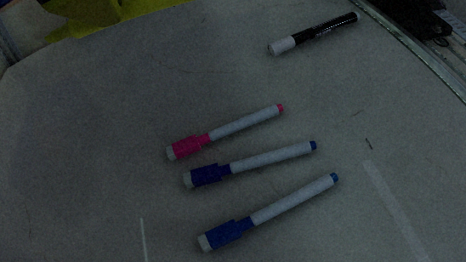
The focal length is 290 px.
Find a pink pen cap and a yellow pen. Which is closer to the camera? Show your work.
Pink pen cap: at (184, 146), depth: about 24.6 cm
Yellow pen: at (139, 2), depth: about 12.1 cm
Comparison: 12.1 < 24.6
Answer: yellow pen
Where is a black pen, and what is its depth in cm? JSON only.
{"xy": [320, 31], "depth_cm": 34.1}
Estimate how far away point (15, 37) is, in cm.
46.7
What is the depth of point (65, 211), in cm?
22.5
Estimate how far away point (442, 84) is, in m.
0.280
